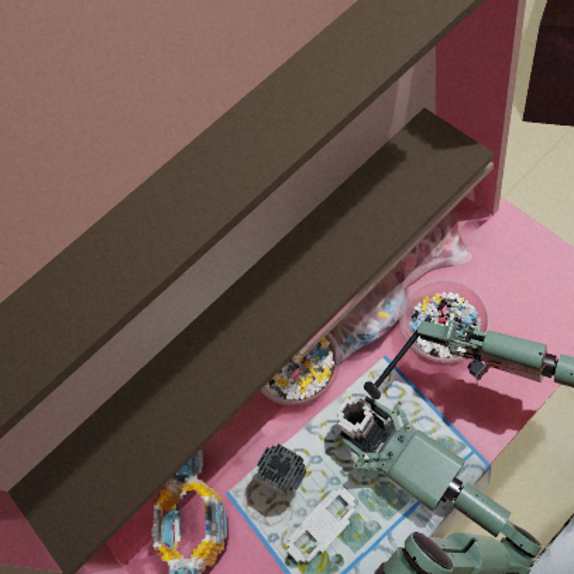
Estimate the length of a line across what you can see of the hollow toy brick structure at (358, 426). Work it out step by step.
Physical size ≈ 6.0 cm
Edges: (349, 437), (372, 411)
Size in pixels = sqrt((372 - 349)^2 + (437 - 411)^2) = 35 px
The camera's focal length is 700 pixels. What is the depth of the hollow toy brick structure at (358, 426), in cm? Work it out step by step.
Depth = focal length * physical size / size in pixels = 700 * 6.0 / 35 = 120.0 cm
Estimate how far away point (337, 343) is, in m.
1.33
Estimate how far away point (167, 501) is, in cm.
122.6
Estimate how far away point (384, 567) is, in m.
0.88
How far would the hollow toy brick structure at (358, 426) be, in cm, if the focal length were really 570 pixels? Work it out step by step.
Depth = focal length * physical size / size in pixels = 570 * 6.0 / 35 = 97.7 cm
